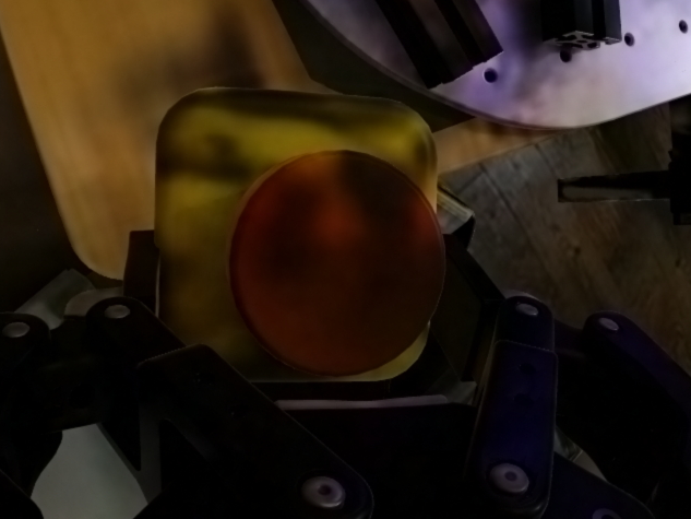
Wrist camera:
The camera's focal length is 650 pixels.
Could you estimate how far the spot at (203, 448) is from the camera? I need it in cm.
Looks like 8.3cm.

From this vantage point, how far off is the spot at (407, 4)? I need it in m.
Approximately 0.218m.

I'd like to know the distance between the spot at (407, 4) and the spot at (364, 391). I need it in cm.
About 65.8cm, straight-line.

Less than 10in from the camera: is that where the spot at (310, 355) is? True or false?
true

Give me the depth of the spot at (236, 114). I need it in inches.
About 5.7in from the camera.

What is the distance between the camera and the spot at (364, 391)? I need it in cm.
About 82.3cm from the camera.

